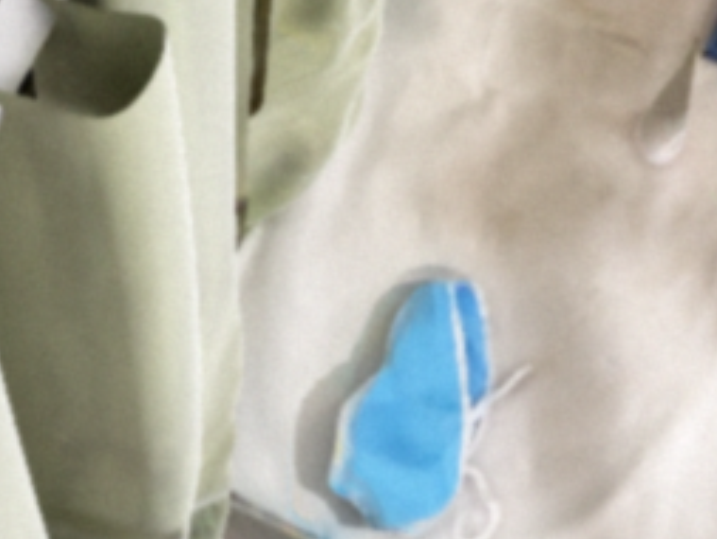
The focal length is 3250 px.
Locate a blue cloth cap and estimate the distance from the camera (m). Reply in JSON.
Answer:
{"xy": [409, 489], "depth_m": 2.665}

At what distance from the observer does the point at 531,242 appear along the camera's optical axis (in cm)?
276.4

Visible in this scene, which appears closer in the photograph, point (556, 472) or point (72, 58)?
point (72, 58)

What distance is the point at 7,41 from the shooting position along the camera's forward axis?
1.279 metres

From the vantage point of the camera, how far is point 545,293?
2.753 m

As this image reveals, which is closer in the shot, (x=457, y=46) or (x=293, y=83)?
(x=293, y=83)

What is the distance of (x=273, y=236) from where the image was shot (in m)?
2.754

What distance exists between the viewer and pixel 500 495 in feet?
8.870

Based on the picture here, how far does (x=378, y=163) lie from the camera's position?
2776mm

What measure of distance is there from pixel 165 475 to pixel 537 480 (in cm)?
87.4

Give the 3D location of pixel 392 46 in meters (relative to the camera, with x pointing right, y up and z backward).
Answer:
(0.029, 0.192, -2.805)

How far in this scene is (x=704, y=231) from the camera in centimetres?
277.5

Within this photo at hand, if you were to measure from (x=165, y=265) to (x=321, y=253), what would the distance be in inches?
50.38

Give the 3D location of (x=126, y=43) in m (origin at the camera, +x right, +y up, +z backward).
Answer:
(-0.093, 0.090, -1.302)

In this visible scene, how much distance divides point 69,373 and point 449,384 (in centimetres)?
102.8

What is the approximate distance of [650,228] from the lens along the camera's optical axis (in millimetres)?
2773

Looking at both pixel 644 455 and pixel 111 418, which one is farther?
pixel 644 455

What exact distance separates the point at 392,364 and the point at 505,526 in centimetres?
16.4
